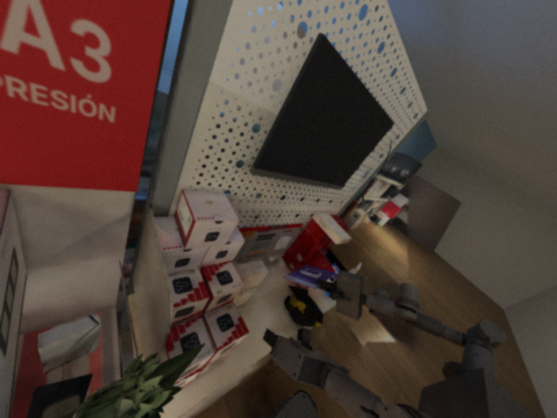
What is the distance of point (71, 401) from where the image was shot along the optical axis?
296 mm

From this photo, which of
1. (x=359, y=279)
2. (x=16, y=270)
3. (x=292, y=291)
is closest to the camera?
(x=16, y=270)

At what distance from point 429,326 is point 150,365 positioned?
1.028m

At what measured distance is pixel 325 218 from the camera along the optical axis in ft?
3.170

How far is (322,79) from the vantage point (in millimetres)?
404

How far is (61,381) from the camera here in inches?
12.02

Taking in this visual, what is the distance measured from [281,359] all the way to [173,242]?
33.9 cm

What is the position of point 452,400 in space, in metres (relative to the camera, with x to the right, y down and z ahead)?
(0.489, 0.536, 0.533)

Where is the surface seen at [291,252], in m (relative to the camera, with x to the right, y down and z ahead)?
(0.073, 0.254, 1.098)

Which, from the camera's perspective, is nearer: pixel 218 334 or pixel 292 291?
pixel 218 334

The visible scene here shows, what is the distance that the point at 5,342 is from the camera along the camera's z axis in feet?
0.844

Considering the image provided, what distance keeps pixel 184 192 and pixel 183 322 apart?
1.133ft

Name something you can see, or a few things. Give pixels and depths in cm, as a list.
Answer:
- green plant (136,401): 24.8 cm
- purple product package (311,275): 85.2 cm
- black wall monitor (314,146): 54.1 cm

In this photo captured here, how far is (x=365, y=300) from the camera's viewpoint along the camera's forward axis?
2.143 feet

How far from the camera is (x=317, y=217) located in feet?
3.134

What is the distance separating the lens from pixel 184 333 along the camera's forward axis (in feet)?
1.542

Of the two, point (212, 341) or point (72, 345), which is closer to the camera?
point (72, 345)

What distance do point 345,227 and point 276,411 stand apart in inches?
44.63
